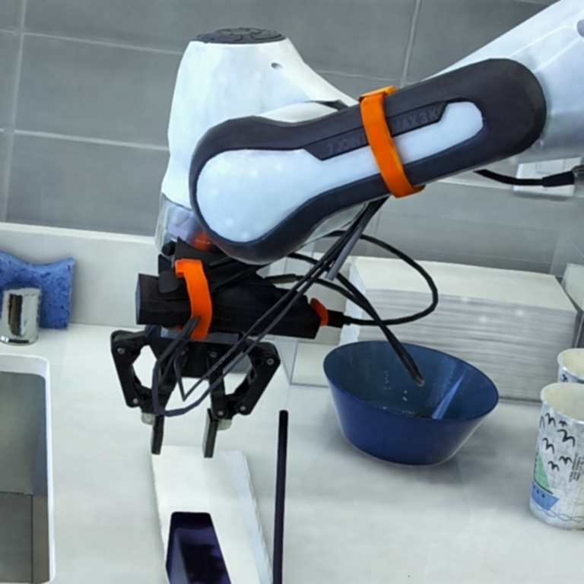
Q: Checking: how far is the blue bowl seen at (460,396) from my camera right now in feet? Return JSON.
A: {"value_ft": 4.8}
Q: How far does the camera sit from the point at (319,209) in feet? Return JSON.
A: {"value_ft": 3.1}
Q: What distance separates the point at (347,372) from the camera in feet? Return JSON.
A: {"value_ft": 4.8}
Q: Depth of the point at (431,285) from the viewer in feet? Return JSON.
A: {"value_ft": 3.9}
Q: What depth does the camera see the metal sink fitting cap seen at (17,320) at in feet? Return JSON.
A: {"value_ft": 4.9}
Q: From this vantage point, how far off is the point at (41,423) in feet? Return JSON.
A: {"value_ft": 4.9}
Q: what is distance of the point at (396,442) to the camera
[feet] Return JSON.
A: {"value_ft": 4.5}
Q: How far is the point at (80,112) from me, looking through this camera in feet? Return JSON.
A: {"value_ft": 5.0}
